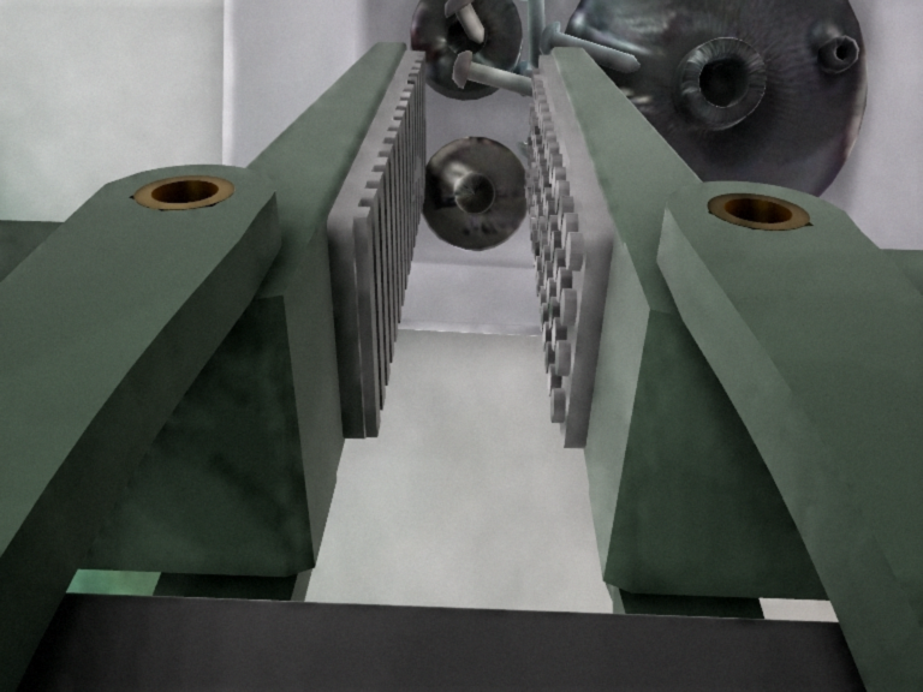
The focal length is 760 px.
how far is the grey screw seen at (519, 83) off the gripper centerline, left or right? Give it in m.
right 0.007 metres
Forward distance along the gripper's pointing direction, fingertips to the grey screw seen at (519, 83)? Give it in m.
0.005 metres
